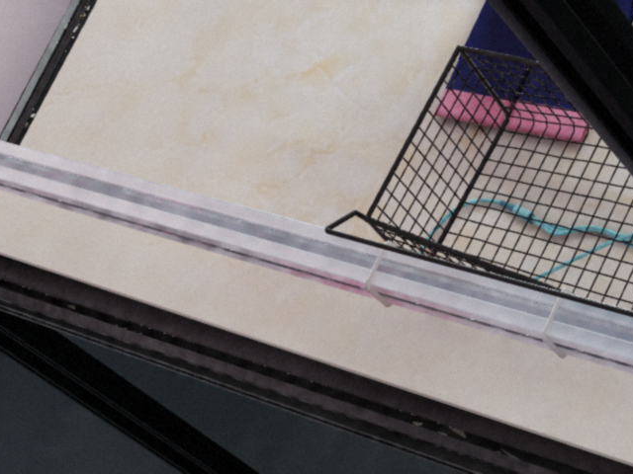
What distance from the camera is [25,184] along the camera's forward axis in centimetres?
162.6

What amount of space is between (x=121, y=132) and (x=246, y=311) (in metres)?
0.284

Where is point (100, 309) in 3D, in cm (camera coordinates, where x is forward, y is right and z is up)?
(214.1, -20.8, -7.0)

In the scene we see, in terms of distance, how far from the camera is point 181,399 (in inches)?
119.14

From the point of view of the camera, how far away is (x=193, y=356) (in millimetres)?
2057

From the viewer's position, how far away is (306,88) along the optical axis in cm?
211.9

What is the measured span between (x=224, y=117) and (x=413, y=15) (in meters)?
0.213

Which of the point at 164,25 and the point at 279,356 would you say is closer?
the point at 279,356

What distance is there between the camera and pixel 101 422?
121.23 inches

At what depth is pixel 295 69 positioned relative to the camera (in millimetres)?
2137

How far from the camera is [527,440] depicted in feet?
6.033

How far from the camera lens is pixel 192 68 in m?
2.206

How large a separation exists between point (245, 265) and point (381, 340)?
18.0 cm

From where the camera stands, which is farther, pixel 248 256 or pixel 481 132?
pixel 481 132

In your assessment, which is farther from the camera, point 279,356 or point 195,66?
point 195,66

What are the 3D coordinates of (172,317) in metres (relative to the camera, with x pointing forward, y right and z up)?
(2.091, -0.135, -0.076)

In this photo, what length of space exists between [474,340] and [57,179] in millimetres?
440
